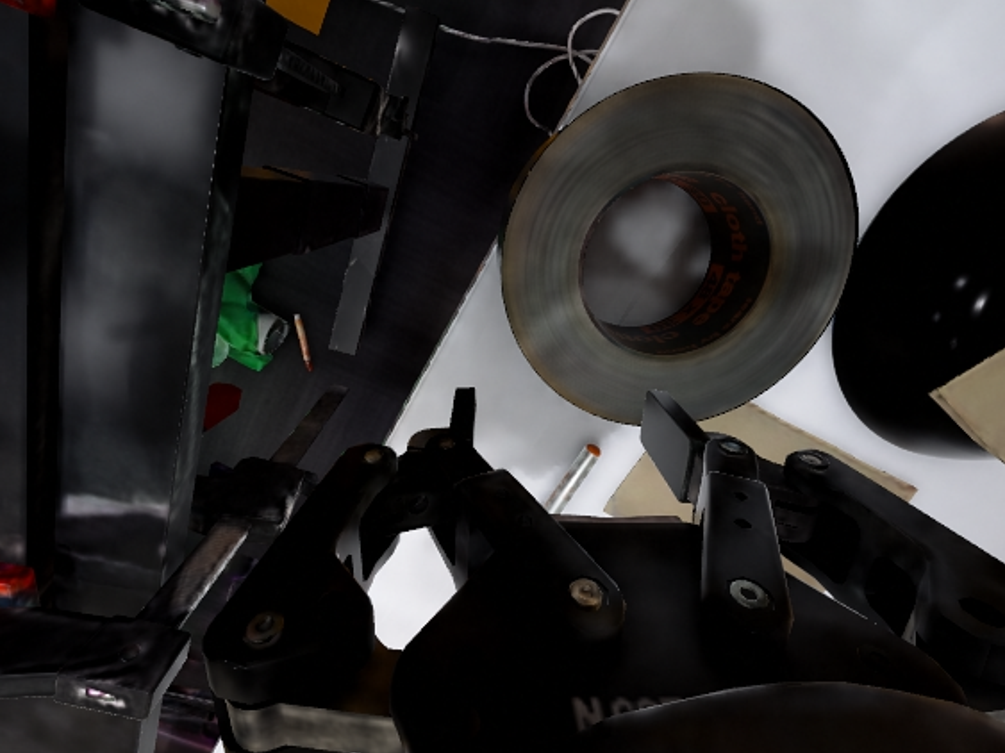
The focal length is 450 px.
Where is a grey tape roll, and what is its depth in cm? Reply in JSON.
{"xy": [702, 120], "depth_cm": 16.9}
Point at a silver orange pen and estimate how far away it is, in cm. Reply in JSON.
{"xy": [588, 461], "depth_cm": 25.7}
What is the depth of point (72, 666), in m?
0.146
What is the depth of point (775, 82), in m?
0.210
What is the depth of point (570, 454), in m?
0.267
